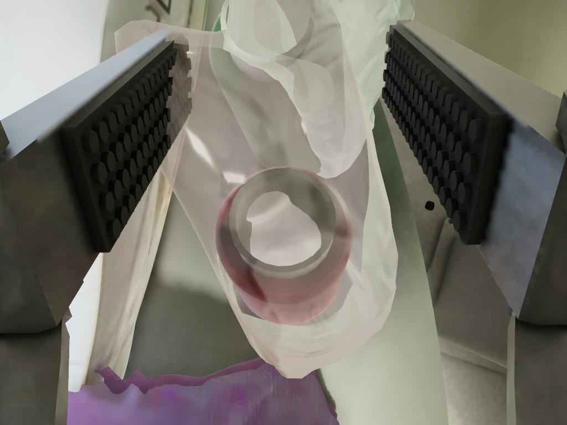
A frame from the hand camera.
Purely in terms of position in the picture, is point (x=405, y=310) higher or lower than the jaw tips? lower
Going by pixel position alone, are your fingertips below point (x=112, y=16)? yes
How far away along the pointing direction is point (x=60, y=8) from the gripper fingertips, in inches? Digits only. 1.6
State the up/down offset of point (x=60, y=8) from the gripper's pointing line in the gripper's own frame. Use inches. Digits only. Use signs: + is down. -0.4
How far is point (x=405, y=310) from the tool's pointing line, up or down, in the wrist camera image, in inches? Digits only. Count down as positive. 5.0
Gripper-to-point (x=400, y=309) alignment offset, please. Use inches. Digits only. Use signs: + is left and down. [-2.2, 5.0]
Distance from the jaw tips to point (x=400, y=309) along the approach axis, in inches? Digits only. 1.6
